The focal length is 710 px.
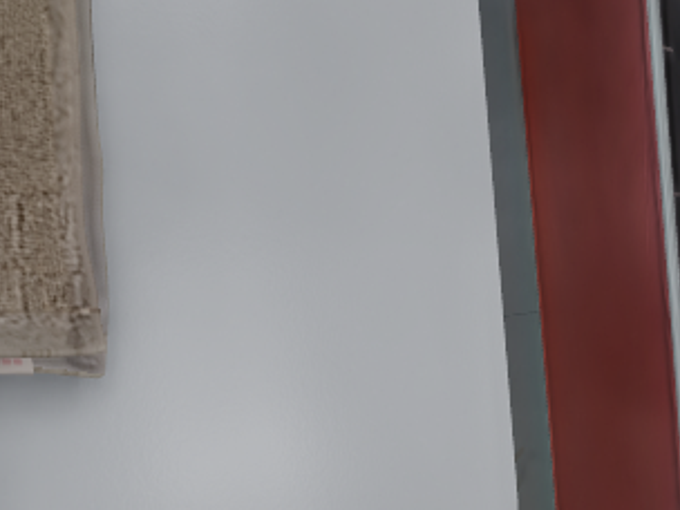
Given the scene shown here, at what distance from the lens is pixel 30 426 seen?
0.260m

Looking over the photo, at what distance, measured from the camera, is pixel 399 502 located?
1.345 feet

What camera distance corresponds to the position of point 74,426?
27.3cm

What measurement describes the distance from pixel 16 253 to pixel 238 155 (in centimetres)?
13.0

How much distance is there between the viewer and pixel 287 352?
359 mm

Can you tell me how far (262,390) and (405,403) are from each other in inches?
4.24

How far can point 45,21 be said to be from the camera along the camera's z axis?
272 mm

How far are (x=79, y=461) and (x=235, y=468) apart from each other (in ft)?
0.270

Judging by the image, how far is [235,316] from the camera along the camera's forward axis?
338mm

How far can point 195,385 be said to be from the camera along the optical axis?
31.8 cm

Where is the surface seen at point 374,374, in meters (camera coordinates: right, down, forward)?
(0.018, 0.068, 0.404)

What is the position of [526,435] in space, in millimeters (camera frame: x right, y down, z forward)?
(490, 491, 2014)

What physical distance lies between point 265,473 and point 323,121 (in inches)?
7.33

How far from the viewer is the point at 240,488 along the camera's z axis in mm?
331

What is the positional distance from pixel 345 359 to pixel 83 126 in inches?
7.31

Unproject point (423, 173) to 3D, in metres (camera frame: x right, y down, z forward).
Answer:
(0.047, -0.047, 0.449)

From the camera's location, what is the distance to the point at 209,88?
0.339 metres
